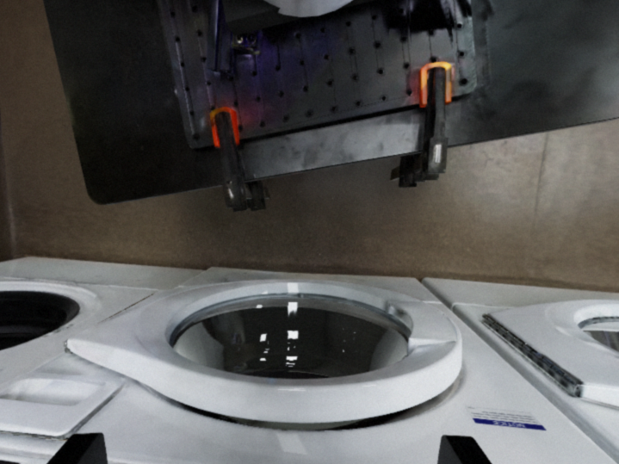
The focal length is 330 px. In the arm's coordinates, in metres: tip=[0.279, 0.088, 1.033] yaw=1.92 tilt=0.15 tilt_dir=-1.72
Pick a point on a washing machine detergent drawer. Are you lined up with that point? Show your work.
Washing machine detergent drawer: pixel (66, 404)
Where the gripper would land: (327, 221)
Offset right in the image ≈ -0.291 m
Offset up in the image ≈ -0.172 m
Image right, in the arm's axes = (cos(yaw), sin(yaw)) = (cos(1.92), sin(1.92)) = (-0.342, 0.940)
Image up, in the arm's axes = (-sin(yaw), cos(yaw)) = (-0.940, -0.342)
Move = offset right * image right + offset up * image up = -0.291 * (-0.342, 0.940) + (-0.172) * (-0.940, -0.342) = (0.261, -0.215) m
New position = tip + move = (0.279, 0.088) + (0.261, -0.215) = (0.540, -0.127) m
Distance to move = sqrt(0.261^2 + (-0.215)^2) = 0.338 m
Lined up (within 0.02 m)? 0.338 >= 0.02, so no
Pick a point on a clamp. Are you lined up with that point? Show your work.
Clamp: pixel (432, 152)
Where the gripper would land: (327, 221)
Offset right in the image ≈ 0.108 m
Offset up in the image ≈ 0.112 m
Image right, in the arm's axes = (cos(yaw), sin(yaw)) = (cos(1.92), sin(1.92)) = (-0.342, 0.940)
Image up, in the arm's axes = (-sin(yaw), cos(yaw)) = (-0.940, -0.342)
Move = offset right * image right + offset up * image up = 0.108 * (-0.342, 0.940) + 0.112 * (-0.940, -0.342) = (-0.142, 0.063) m
New position = tip + move = (0.279, 0.088) + (-0.142, 0.063) = (0.137, 0.151) m
Distance to move = sqrt((-0.142)^2 + 0.063^2) = 0.155 m
Lined up (within 0.02 m)? 0.155 >= 0.02, so no
